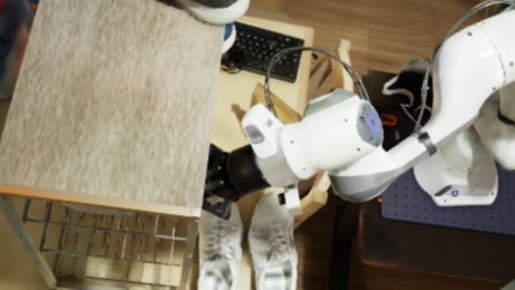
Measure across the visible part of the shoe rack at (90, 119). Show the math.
Real size ~ 29.9 cm
Edge pixels: (6, 116), (208, 156)
Apparent size = sqrt((208 - 6)**2 + (156 - 116)**2) = 206 px
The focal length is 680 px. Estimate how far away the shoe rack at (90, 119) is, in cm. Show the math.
Depth = focal length * real size / apparent size = 680 * 29.9 / 206 = 98.7 cm
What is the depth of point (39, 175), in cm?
96.9
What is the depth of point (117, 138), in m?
1.009
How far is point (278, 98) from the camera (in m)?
1.546
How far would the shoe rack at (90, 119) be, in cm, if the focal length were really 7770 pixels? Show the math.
Depth = focal length * real size / apparent size = 7770 * 29.9 / 206 = 1127.8 cm
